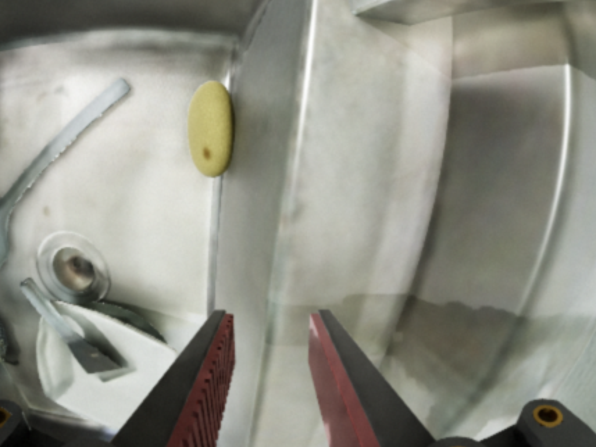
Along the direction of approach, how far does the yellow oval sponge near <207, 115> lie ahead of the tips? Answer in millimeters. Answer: 143 millimeters.
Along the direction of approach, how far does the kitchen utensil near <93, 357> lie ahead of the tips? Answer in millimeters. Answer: 195 millimeters.
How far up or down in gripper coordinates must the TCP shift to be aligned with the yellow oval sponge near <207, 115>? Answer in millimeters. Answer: Up: 134 millimeters.
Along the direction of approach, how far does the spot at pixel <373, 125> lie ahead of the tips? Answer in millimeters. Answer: 11 millimeters.
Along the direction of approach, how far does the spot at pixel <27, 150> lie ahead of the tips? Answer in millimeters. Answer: 148 millimeters.
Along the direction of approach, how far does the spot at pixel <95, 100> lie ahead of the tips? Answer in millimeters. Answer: 155 millimeters.
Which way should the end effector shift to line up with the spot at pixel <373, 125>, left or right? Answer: Right.
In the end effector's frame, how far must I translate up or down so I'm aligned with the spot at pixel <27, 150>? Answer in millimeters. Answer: Up: 123 millimeters.
